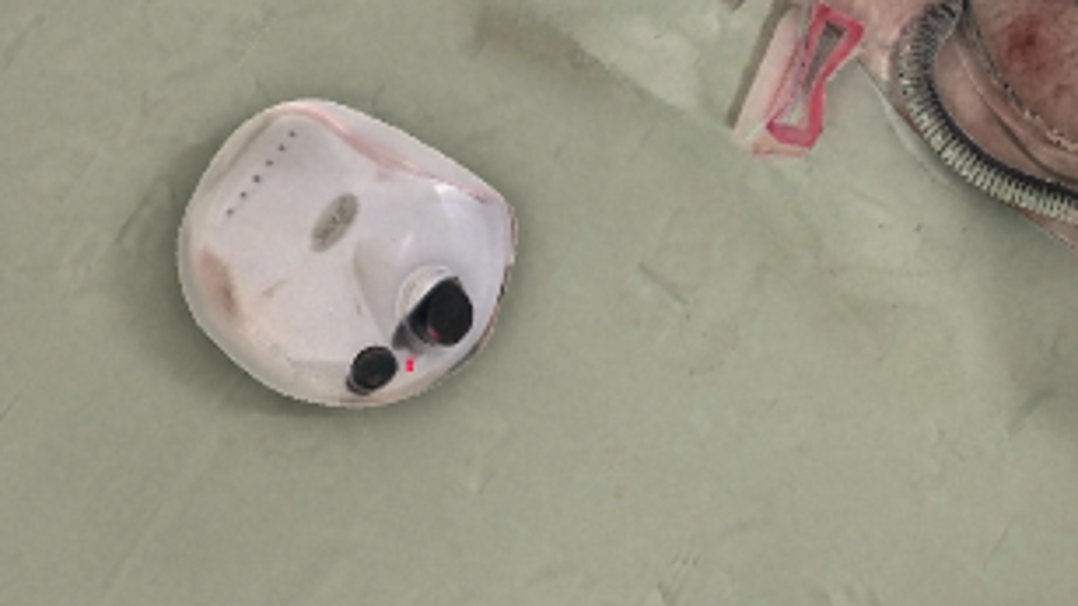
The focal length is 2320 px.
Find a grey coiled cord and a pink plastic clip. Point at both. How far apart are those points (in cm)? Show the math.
Grey coiled cord: at (918, 78), depth ≈ 110.9 cm
Pink plastic clip: at (813, 120), depth ≈ 111.8 cm
Gap in the image plane ≈ 5.3 cm
Depth gap = 111.8 − 110.9 = 0.9 cm
Distance = √(gap in the image plane² + depth gap²) = √(5.3² + 0.9²) = 5.4 cm
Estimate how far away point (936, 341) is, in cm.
109.9
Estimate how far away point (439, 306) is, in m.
1.021
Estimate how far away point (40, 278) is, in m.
1.086
